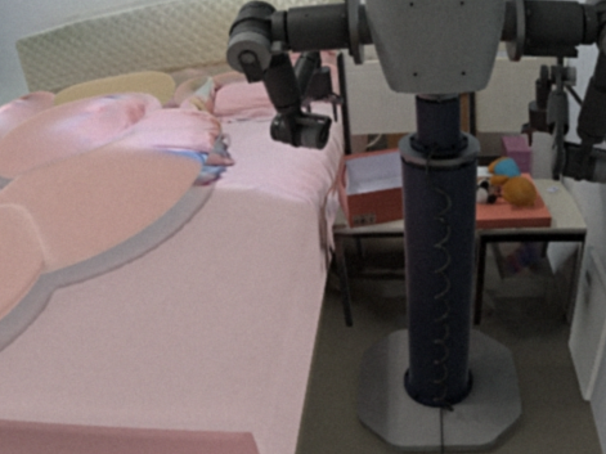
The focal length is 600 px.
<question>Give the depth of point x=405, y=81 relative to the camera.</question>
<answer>1.18 m</answer>
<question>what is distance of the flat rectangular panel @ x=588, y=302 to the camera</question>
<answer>1.61 m</answer>
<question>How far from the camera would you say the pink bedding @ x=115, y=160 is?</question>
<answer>1.89 m</answer>
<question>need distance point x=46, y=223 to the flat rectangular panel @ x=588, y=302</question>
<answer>1.59 m</answer>
